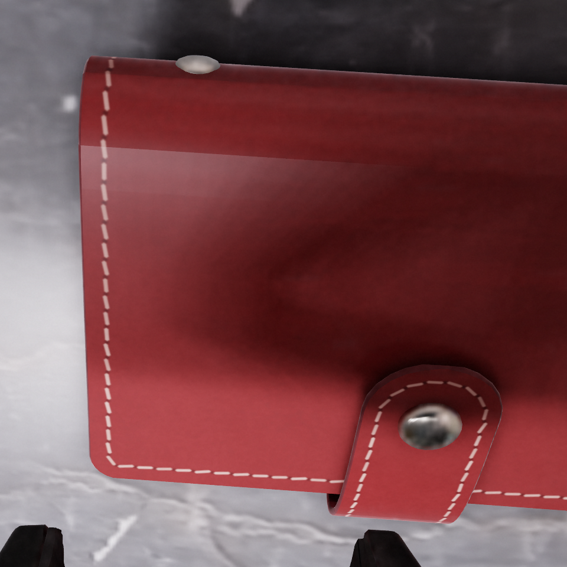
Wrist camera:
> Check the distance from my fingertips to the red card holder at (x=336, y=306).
45 mm
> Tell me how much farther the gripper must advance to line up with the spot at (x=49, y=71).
73 mm
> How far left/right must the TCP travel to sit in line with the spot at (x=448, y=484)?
right: 40 mm
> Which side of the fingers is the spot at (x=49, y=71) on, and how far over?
left: 26 mm
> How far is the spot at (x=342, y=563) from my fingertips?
84 mm
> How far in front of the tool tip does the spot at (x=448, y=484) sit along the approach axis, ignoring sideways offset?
35 mm
